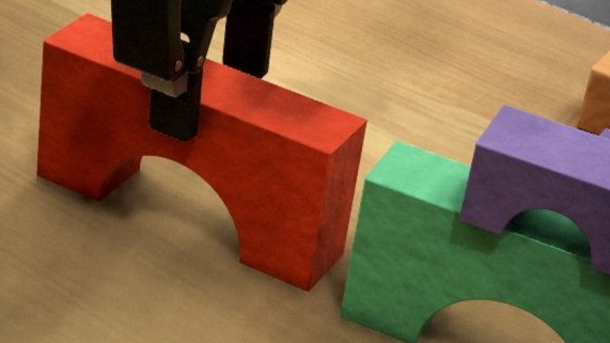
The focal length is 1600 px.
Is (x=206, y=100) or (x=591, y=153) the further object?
(x=206, y=100)

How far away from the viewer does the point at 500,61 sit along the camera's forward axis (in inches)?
36.55

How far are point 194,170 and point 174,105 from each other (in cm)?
3.9

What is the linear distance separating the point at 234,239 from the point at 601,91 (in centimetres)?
23.2

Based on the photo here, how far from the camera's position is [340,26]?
3.080ft

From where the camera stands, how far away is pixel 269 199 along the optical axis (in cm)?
70.6

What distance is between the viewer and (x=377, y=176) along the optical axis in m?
0.670

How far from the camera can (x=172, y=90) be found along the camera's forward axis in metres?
0.673

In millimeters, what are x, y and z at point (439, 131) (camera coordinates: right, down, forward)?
(71, -21, 853)

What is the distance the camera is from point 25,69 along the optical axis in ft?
2.788

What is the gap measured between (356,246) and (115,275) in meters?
0.110

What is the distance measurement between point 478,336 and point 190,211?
150 mm

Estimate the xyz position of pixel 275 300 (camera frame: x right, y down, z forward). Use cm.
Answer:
(-1.3, 5.7, 71.2)

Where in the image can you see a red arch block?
(92, 123)

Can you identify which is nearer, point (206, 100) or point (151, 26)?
point (151, 26)

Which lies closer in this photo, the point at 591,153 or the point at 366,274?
the point at 591,153

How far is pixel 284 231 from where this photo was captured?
71.0cm

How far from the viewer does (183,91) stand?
2.239 feet
